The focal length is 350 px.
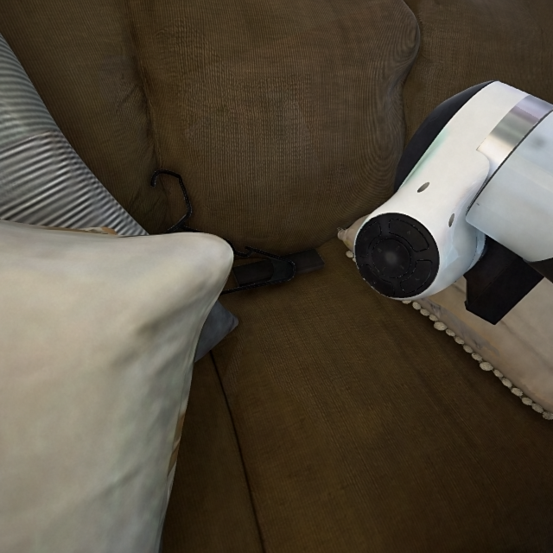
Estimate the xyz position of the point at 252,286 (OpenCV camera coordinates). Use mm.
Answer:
(-45, 19, 672)

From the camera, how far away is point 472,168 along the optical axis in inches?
9.78

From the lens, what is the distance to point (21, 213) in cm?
36.1

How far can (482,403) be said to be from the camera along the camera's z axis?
0.545 m

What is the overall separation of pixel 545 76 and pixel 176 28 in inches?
31.46

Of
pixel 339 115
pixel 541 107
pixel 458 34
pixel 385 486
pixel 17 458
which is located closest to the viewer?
pixel 17 458

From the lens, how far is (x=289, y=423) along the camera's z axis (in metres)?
0.499

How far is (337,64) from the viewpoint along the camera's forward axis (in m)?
0.595

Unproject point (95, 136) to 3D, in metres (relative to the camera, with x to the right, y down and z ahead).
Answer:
(-0.261, -0.202, 0.511)

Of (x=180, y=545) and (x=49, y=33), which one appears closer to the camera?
(x=180, y=545)

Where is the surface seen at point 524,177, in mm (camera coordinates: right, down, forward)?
(165, -66, 236)

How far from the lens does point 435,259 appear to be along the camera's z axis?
0.252 meters

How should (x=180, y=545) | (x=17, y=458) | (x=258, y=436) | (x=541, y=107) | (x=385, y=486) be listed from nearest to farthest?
1. (x=17, y=458)
2. (x=541, y=107)
3. (x=180, y=545)
4. (x=385, y=486)
5. (x=258, y=436)

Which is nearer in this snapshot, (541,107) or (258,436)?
(541,107)

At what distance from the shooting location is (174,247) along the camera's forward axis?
0.258m

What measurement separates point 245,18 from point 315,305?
0.480 m

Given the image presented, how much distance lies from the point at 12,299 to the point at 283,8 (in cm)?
59.3

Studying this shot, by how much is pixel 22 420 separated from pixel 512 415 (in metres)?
0.622

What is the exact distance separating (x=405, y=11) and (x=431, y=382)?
0.682 m

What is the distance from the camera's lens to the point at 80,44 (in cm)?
48.6

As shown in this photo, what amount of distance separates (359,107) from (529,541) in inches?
26.85

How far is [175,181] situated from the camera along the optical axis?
0.620 metres
